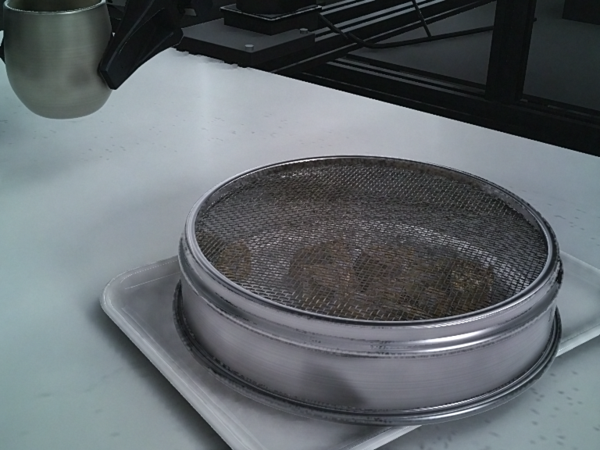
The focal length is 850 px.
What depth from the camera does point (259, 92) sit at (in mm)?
824

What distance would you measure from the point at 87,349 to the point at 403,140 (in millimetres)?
369

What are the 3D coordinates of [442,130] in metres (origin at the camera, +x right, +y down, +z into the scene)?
(0.125, -0.082, 0.743)

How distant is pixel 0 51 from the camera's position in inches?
23.49

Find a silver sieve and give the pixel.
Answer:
(292, 345)

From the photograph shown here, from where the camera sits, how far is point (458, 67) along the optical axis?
38.88 inches

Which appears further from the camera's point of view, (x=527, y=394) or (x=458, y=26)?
(x=458, y=26)

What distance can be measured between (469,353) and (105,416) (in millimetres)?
169

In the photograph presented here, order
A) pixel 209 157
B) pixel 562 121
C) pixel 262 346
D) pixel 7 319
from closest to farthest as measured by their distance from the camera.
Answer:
pixel 262 346
pixel 7 319
pixel 209 157
pixel 562 121

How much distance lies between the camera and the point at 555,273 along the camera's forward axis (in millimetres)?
408

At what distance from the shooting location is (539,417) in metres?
0.40

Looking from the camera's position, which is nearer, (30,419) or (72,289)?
(30,419)

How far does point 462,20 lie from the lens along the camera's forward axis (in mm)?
1195

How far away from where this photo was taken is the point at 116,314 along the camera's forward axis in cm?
44.8

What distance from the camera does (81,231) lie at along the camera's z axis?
55.7cm

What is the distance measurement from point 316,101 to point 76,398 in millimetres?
461

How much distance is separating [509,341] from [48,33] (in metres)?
0.36

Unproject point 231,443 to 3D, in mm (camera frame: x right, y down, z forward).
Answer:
(-29, 93, 362)
